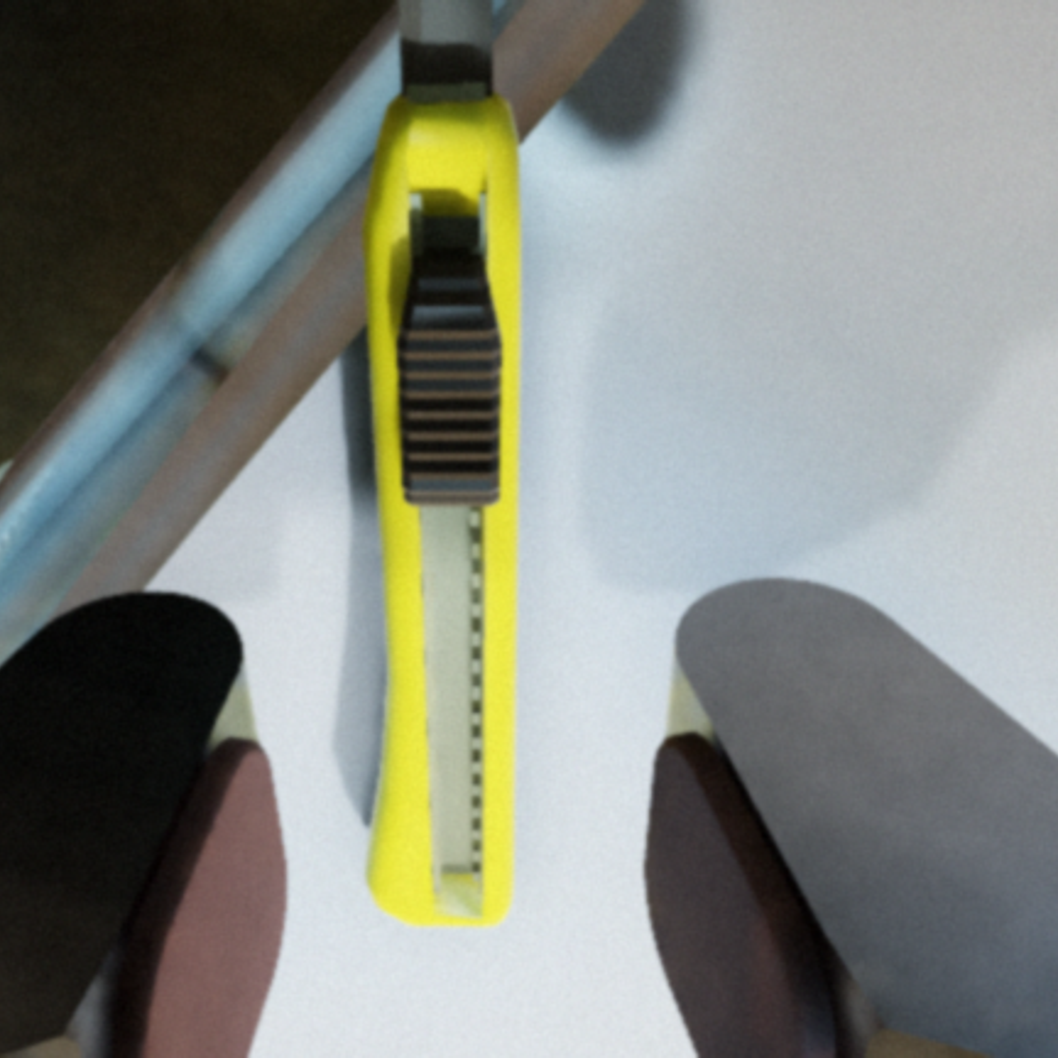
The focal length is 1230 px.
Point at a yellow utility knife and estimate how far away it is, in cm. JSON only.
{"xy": [437, 838], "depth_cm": 16.8}
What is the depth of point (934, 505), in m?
0.147
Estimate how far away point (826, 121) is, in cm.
12.0
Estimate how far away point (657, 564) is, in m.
0.152
